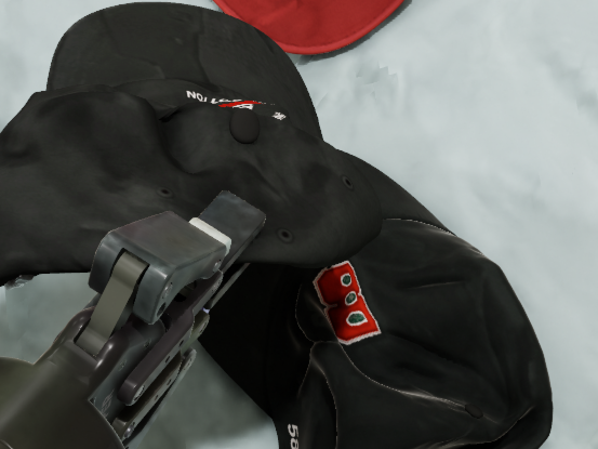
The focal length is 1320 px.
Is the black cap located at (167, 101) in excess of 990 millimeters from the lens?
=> no
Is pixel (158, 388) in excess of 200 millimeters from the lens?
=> yes
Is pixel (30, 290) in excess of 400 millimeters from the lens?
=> yes
